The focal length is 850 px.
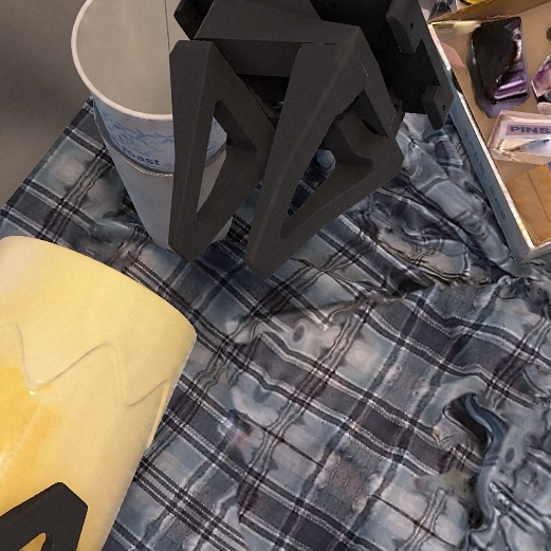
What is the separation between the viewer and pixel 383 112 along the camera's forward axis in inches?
12.34

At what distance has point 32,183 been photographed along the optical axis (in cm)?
64.3

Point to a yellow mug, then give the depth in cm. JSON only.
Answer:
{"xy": [42, 333], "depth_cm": 27.6}

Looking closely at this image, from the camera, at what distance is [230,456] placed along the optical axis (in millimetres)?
589

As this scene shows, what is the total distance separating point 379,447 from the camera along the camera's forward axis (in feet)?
1.92

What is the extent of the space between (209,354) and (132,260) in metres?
0.09

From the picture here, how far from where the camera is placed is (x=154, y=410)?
304 mm

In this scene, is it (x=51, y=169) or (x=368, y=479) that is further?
(x=51, y=169)

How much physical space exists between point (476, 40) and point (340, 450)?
0.32 metres

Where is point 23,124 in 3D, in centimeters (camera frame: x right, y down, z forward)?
(-43.3, -26.0, 147.8)

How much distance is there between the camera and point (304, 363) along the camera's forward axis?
61.7 centimetres

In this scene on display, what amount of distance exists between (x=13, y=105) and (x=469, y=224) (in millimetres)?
1081

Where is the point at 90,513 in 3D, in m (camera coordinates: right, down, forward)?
(-0.061, 0.078, 0.280)

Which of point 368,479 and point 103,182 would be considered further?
point 103,182

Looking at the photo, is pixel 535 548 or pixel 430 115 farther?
pixel 535 548

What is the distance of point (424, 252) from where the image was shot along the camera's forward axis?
25.29 inches

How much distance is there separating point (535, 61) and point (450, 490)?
328 mm

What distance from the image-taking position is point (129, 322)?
0.942ft
